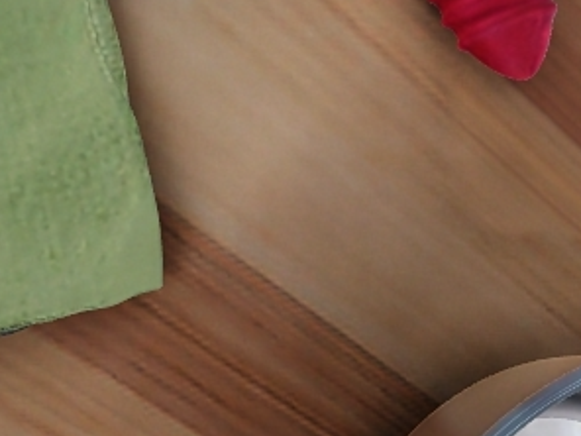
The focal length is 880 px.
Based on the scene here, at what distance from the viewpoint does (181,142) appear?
155 mm

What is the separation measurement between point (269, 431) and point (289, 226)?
3.8 cm

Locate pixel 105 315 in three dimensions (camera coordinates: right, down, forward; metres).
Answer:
(-0.032, 0.017, 0.154)

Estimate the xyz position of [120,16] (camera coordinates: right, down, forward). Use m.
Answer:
(-0.028, -0.034, 0.151)

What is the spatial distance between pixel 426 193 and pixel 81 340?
0.070 meters

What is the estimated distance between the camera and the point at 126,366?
15.5cm

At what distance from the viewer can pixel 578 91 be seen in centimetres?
17.8

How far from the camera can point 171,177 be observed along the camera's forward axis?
0.155 m

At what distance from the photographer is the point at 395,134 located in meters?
0.167

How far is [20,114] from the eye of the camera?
137 mm

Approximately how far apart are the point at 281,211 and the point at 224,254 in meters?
0.013

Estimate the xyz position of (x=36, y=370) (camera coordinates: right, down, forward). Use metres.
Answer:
(-0.043, 0.026, 0.151)

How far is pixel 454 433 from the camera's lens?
0.145m

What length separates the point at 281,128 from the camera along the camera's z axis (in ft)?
0.527

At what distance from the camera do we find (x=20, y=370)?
0.150m

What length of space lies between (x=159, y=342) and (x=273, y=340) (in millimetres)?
21
